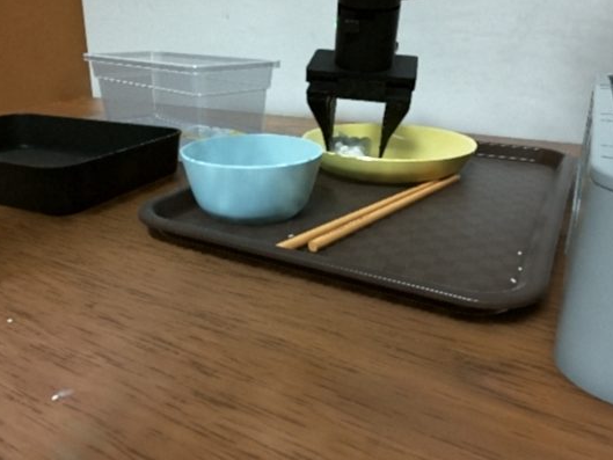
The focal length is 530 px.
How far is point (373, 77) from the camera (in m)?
0.482
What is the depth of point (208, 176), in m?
0.406
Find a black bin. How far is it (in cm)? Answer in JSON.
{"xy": [112, 161], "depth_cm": 47.8}
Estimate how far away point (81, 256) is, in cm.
38.0
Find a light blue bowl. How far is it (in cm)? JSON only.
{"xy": [278, 187], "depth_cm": 40.4}
